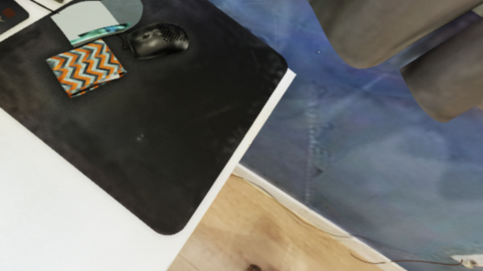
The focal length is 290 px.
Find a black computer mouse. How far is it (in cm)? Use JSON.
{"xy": [153, 46], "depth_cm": 51.6}
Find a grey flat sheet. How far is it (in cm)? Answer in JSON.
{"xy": [120, 7], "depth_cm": 54.4}
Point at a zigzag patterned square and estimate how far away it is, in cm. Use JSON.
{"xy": [85, 68], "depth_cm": 47.1}
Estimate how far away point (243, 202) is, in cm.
125.4
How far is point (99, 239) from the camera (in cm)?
38.5
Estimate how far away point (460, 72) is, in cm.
43.1
